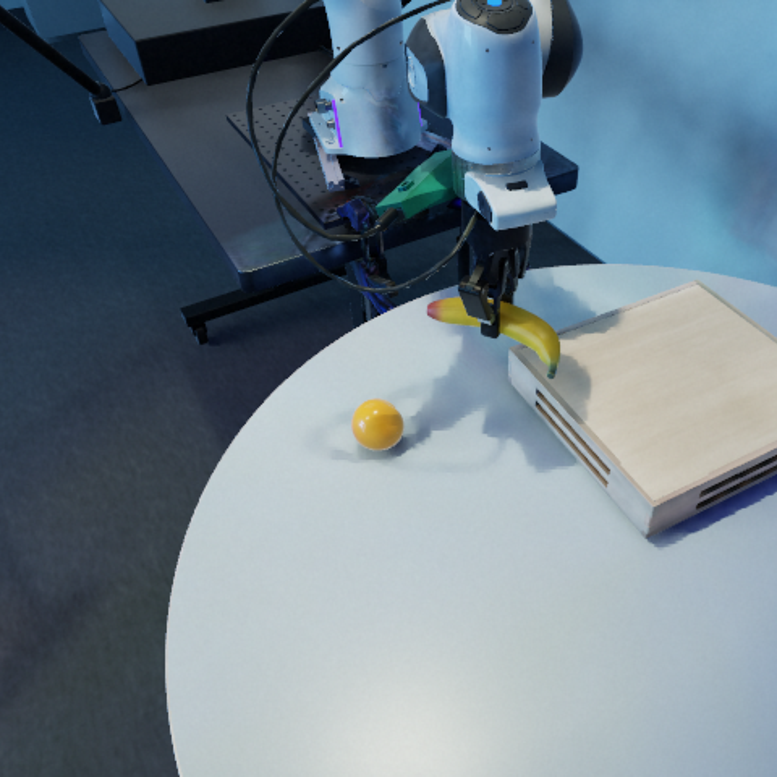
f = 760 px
Question: Not the length, the width: how wide is the round fruit, in meters? Digits only.
Answer: 0.060

Question: What depth would a depth sensor at the camera report for the round fruit, in meters? Digits only.
Answer: 0.851

Question: Between the wooden crate @ x=698, y=428 and the yellow banana @ x=526, y=329, what's the distance, in meters? Digits only.
Answer: 0.217

Question: How far back from the lens is the yellow banana @ x=526, y=329, in meters? Digits only.
Answer: 0.856

